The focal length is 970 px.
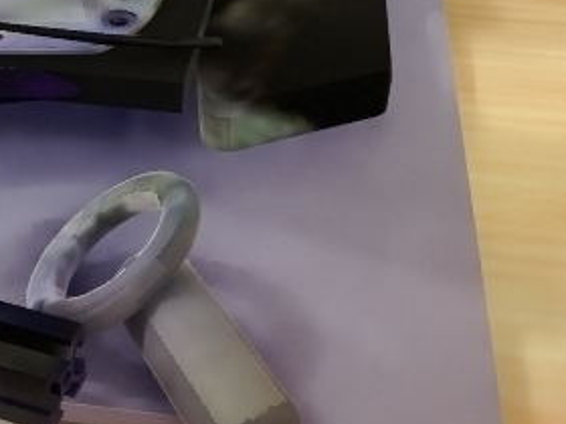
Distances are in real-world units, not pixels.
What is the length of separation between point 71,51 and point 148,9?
0.05 metres

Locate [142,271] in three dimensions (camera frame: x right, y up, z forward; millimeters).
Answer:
(-46, -19, 313)

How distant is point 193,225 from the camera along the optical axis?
1.074 feet

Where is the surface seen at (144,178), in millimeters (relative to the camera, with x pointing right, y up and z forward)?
(-51, 12, 354)

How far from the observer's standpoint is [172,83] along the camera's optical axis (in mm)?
408

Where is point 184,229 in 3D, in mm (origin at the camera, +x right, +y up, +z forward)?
(-33, -6, 324)

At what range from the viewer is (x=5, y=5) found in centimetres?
42.5

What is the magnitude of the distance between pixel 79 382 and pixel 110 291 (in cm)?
3.1

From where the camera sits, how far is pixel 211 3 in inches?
19.11

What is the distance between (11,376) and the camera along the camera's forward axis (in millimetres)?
286

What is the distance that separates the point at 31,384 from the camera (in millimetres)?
285

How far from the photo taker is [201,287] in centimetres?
32.3

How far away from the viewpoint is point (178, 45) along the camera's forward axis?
42.3 cm

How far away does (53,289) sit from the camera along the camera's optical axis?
1.095 feet
